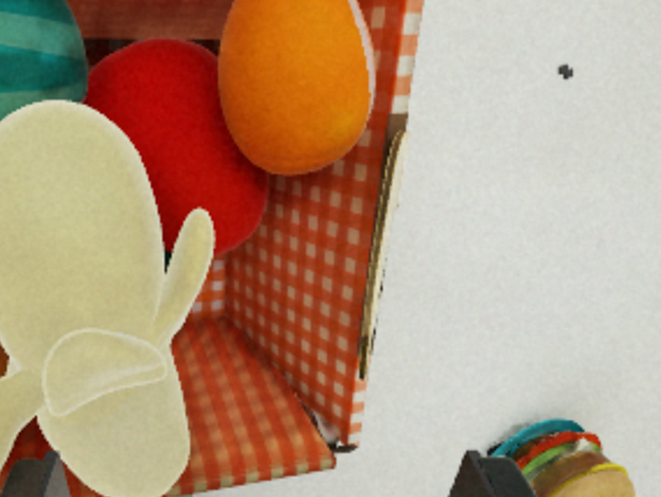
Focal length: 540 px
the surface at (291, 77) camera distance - 0.149 metres
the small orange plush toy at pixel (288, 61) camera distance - 0.148 metres
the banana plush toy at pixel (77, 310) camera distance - 0.127 metres
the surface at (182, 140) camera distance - 0.169 metres
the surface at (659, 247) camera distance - 0.412 metres
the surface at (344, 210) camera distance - 0.200 metres
